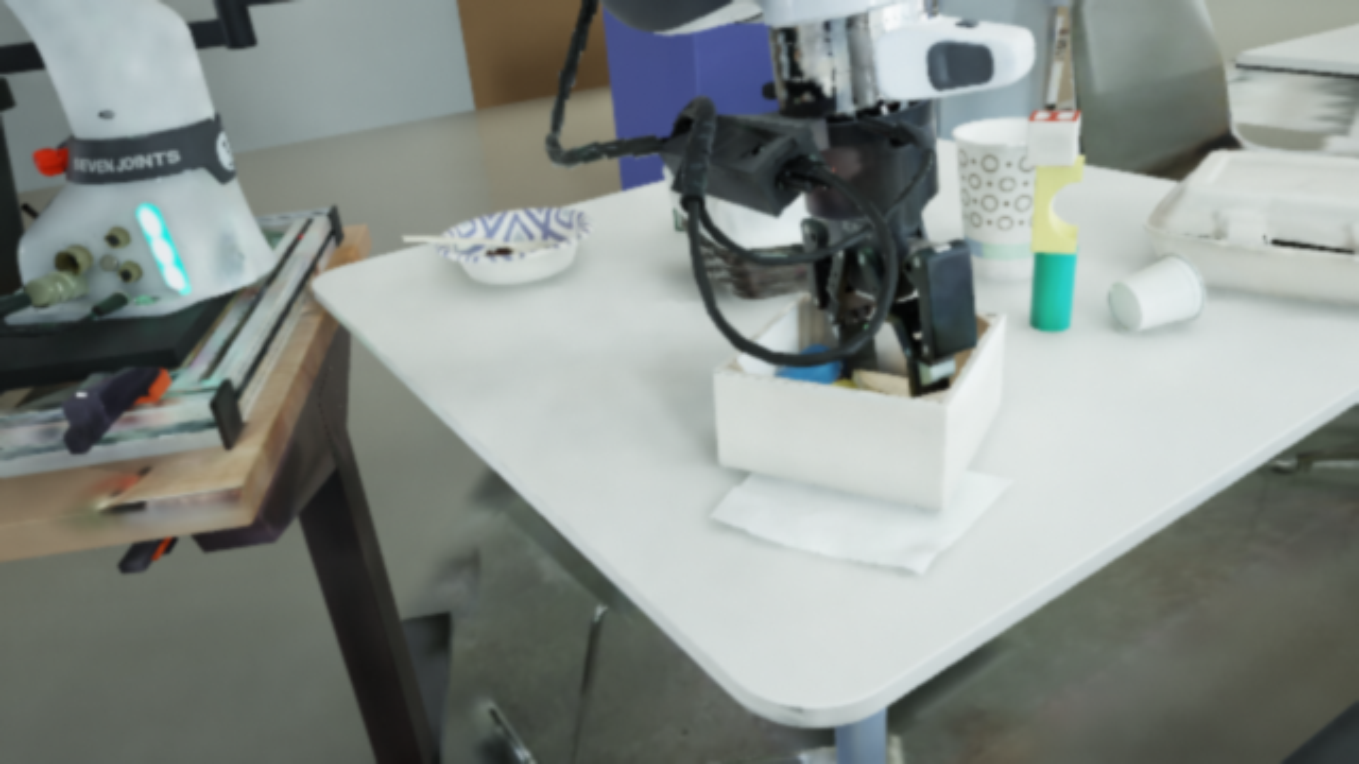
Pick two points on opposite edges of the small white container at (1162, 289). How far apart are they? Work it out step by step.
True size ~ 4.1 cm
Edge pixels: (1143, 269), (1169, 322)
Size in the image = sqrt((1169 - 1143)**2 + (322 - 269)**2) = 59 px
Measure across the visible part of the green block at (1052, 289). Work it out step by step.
True size ~ 5.8 cm
Edge pixels: (1048, 330), (1056, 252)
Size in the image = sqrt((1056 - 1048)**2 + (330 - 252)**2) = 78 px
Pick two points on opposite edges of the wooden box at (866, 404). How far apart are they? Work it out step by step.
True size ~ 16.8 cm
Edge pixels: (715, 396), (995, 412)
Size in the image = sqrt((995 - 715)**2 + (412 - 396)**2) = 280 px
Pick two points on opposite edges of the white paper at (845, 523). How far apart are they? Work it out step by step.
True size ~ 12.7 cm
Edge pixels: (726, 523), (972, 523)
Size in the image = 972 - 726 = 246 px
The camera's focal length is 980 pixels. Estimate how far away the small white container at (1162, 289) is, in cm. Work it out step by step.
Distance from the camera = focal length * true size / size in the image = 980 * 4.1 / 59 = 68.1 cm
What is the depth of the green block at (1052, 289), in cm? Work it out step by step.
Distance from the camera = focal length * true size / size in the image = 980 * 5.8 / 78 = 72.9 cm
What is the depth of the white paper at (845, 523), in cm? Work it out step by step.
Distance from the camera = focal length * true size / size in the image = 980 * 12.7 / 246 = 50.6 cm
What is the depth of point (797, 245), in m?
0.79
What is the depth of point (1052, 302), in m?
0.69
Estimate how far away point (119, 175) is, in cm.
79.8
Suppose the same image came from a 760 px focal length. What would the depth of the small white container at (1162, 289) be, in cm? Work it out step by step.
Distance from the camera = focal length * true size / size in the image = 760 * 4.1 / 59 = 52.8 cm
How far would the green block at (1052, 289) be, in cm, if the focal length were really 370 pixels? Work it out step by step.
Distance from the camera = focal length * true size / size in the image = 370 * 5.8 / 78 = 27.5 cm
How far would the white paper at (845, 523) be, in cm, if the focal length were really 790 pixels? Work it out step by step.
Distance from the camera = focal length * true size / size in the image = 790 * 12.7 / 246 = 40.8 cm
